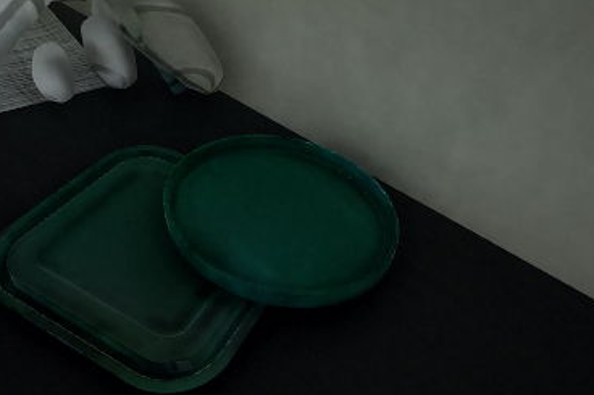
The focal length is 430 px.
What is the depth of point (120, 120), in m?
0.208
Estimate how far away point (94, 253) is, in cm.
14.6
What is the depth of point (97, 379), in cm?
12.2
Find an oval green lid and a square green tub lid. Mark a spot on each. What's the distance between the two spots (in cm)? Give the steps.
Oval green lid: at (246, 241), depth: about 14.8 cm
Square green tub lid: at (104, 245), depth: about 14.8 cm
Gap in the image plane: about 4.9 cm
Depth gap = 14.8 - 14.8 = 0.0 cm
Distance = sqrt(gap in the image plane^2 + depth gap^2) = sqrt(4.9^2 + 0.0^2) = 4.9 cm
